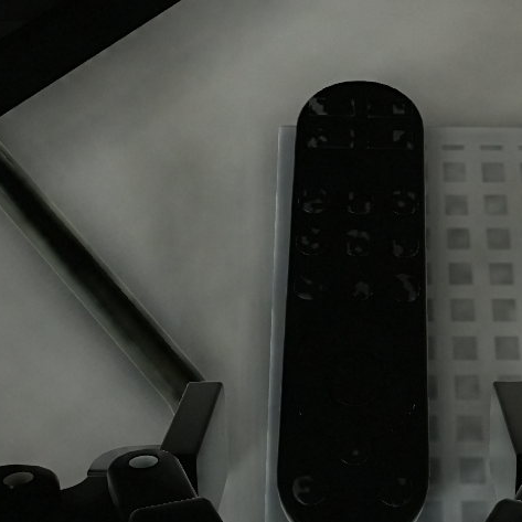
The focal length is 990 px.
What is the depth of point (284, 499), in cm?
21.1
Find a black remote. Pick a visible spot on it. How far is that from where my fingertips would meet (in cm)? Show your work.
Where the fingertips would meet: at (357, 420), depth: about 21.2 cm
Black remote: at (344, 284), depth: about 23.4 cm
Ahead = object depth - fingertip depth = 23.4 - 21.2 = 2.2 cm
Right of the fingertips: about -0.3 cm
Down from the fingertips: about -3.0 cm
Distance = sqrt(ahead^2 + right^2 + down^2) = sqrt(2.2^2 + (-0.3)^2 + (-3.0)^2) = 3.7 cm
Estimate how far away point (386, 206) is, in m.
0.24
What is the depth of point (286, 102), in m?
0.30
